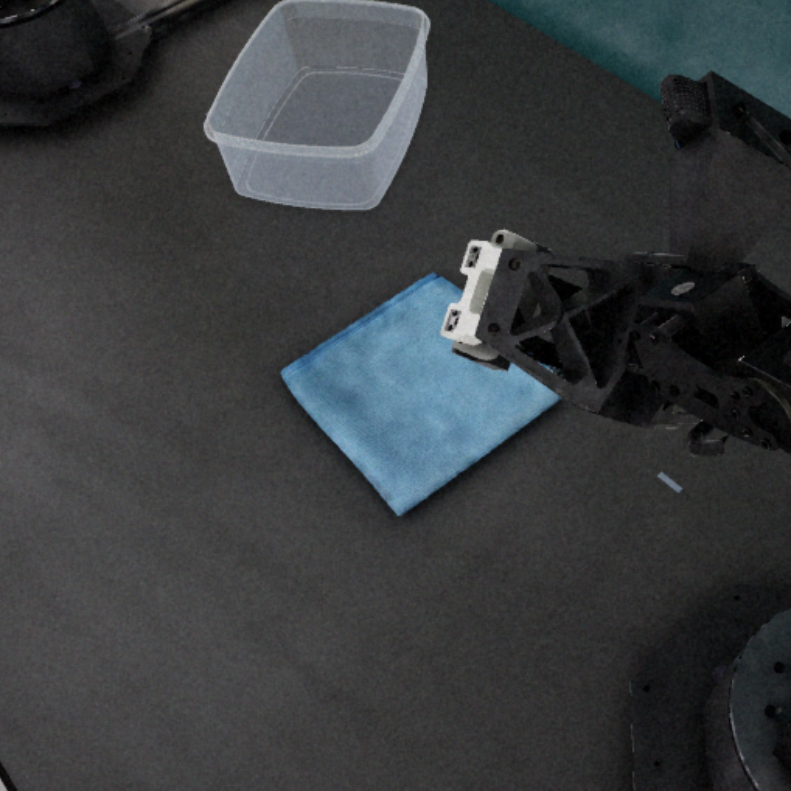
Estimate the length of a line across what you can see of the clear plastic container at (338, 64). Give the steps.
Real size ≈ 17.1 cm
Edges: (220, 87), (419, 115)
Size in the image = √((419 − 220)² + (115 − 87)²) = 201 px
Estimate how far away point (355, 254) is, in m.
0.819
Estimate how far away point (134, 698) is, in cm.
59.8
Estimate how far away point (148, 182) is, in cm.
88.3
